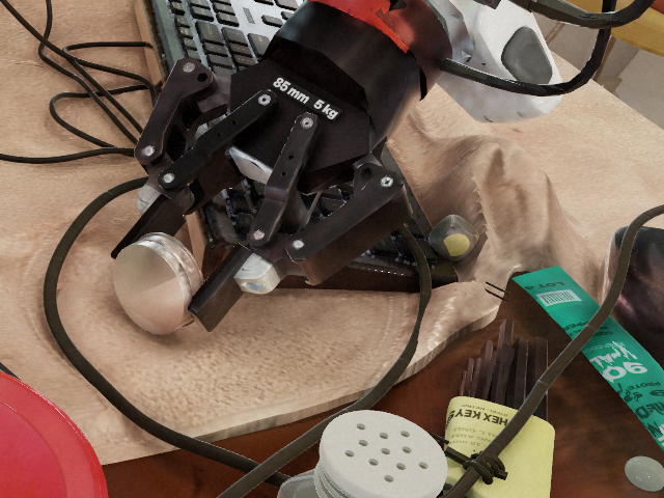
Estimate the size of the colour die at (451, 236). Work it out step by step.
True size ≈ 2.4 cm
Endpoints: (438, 223), (468, 253)
Size in pixels = √((468 − 438)² + (253 − 223)²) = 42 px
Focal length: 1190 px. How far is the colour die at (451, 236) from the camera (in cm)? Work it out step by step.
Depth = focal length × true size ÷ size in pixels = 1190 × 2.4 ÷ 42 = 68.0 cm
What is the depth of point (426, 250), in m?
0.63
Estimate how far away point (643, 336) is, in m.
0.62
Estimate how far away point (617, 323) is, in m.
0.61
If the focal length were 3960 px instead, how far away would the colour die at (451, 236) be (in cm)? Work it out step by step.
Depth = focal length × true size ÷ size in pixels = 3960 × 2.4 ÷ 42 = 226.3 cm
